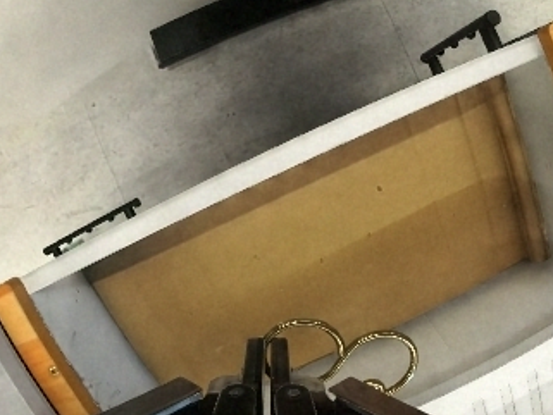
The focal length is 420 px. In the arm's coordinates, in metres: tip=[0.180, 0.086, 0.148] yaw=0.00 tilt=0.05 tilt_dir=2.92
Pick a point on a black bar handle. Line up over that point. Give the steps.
Black bar handle: at (486, 30)
Where the gripper would land: (278, 268)
Error right in the picture ≈ 0.184 m
Error up in the picture ≈ 0.194 m
Picture right, in the arm's axes = (cos(yaw), sin(yaw)) = (cos(0.00), sin(0.00)) = (1.000, 0.000)
Picture up, in the arm's axes = (-sin(yaw), cos(yaw)) = (0.000, 1.000)
Move = error right × picture right + error up × picture up = 0.184 × (1.000, 0.000) + 0.194 × (0.000, 1.000) = (0.184, 0.194) m
Target = tip + move = (0.180, 0.086) + (0.184, 0.194) = (0.364, 0.280) m
Distance to move = √(0.184² + 0.194²) = 0.267 m
Lined up already (within 0.02 m)? 0.267 ≥ 0.02, so no
